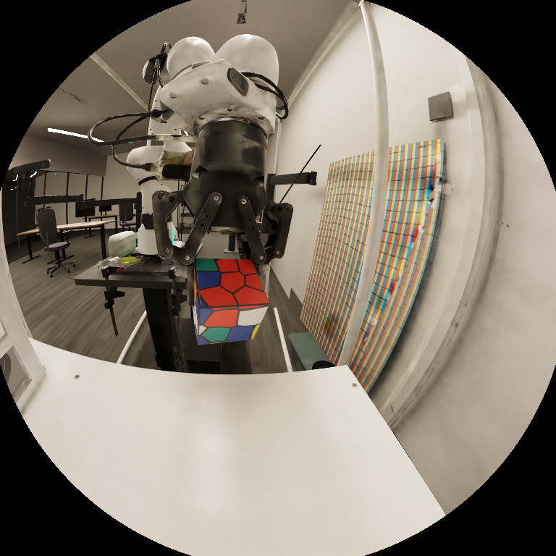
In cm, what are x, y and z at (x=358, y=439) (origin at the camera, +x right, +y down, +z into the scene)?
(6.8, 13.5, 12.1)

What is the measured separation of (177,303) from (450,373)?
3.310 ft

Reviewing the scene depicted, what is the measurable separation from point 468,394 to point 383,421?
2.380 feet

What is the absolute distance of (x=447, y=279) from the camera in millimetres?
504

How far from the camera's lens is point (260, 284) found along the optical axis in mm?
174

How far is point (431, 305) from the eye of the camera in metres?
0.563

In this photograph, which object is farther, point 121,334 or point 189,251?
point 121,334

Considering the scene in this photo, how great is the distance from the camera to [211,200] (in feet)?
0.516

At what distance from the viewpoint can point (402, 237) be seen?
2.225 feet

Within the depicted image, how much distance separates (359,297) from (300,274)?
60.21 inches

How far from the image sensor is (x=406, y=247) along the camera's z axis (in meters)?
0.661

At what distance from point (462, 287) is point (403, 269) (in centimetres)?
26.0

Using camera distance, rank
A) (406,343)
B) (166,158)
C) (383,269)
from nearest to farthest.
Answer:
(166,158) < (406,343) < (383,269)

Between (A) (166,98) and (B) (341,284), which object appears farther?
(B) (341,284)

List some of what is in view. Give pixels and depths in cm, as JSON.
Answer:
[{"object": "headset", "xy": [119, 241], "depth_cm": 61.1}, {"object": "colored puzzle cube", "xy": [241, 300], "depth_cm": 15.3}]

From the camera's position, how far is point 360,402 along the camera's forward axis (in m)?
0.161

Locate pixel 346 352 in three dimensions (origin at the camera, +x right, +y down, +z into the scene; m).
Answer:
(0.191, 0.207, 0.511)

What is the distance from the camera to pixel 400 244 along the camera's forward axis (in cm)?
69.0
